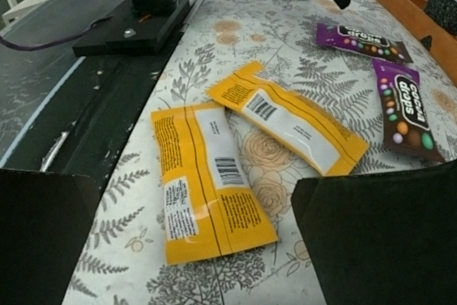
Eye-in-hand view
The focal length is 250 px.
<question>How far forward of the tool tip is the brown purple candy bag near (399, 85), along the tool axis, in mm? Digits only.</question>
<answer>119</answer>
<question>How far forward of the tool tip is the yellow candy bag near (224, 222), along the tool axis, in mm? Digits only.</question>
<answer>22</answer>
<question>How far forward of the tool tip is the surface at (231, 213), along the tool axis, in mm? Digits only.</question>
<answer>26</answer>
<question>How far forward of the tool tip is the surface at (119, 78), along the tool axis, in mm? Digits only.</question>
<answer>194</answer>
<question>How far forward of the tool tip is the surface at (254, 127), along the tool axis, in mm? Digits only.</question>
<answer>107</answer>
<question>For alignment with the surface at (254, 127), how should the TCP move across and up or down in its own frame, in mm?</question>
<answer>47 right, 43 down</answer>
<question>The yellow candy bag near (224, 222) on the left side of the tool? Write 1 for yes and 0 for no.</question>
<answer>0</answer>
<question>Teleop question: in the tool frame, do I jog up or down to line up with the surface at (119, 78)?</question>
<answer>down</answer>
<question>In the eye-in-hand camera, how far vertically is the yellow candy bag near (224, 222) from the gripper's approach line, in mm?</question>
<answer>55 down</answer>
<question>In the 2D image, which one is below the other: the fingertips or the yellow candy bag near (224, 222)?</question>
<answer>the yellow candy bag near (224, 222)</answer>
